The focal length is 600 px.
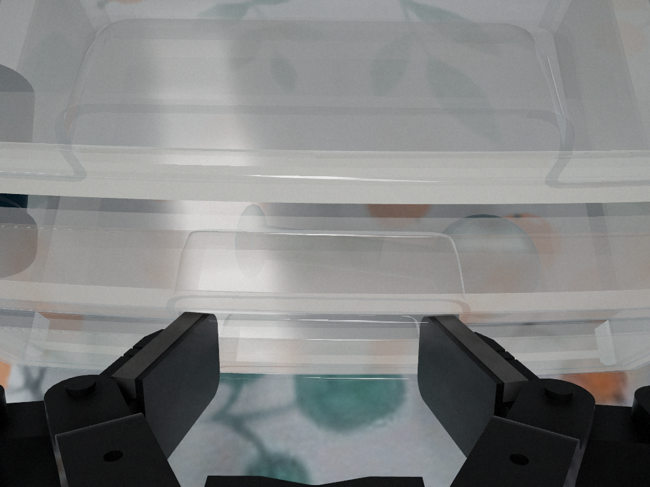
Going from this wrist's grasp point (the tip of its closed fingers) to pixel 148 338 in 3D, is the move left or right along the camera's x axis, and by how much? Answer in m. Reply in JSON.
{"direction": "left", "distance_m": 0.039}

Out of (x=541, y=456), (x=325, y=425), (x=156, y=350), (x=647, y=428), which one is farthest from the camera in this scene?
(x=325, y=425)

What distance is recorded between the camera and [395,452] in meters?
0.20

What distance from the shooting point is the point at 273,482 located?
3.37 inches

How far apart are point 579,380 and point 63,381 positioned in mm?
171

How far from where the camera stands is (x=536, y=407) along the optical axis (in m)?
0.10

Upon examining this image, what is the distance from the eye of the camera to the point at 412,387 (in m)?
0.21

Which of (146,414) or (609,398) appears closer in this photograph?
(146,414)

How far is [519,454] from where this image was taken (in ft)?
0.27

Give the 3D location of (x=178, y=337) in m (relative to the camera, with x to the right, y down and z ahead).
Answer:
(-0.032, 0.020, 0.131)

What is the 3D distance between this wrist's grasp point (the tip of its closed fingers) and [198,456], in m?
0.08

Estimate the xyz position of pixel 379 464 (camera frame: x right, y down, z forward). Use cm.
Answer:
(1.8, 7.3, 19.9)

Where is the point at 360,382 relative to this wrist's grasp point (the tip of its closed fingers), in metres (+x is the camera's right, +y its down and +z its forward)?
(0.014, 0.022, 0.057)

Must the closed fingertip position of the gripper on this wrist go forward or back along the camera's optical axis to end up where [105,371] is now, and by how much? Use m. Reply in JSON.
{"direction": "back", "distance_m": 0.028}

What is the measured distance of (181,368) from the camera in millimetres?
129

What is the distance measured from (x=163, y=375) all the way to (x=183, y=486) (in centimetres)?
9.3

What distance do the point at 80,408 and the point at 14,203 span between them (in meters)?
0.06

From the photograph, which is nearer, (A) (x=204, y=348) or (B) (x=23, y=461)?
(B) (x=23, y=461)

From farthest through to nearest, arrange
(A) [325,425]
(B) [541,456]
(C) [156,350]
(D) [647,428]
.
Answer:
1. (A) [325,425]
2. (C) [156,350]
3. (D) [647,428]
4. (B) [541,456]

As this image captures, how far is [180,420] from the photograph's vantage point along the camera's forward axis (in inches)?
5.13

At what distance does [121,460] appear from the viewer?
7.9cm

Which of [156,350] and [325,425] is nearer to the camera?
[156,350]

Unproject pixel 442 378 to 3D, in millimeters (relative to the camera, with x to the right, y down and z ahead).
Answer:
(27, 31, 136)

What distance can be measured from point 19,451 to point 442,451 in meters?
0.14

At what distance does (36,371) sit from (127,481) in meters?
0.16

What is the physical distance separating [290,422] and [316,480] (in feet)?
0.07

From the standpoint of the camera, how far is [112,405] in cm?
10.2
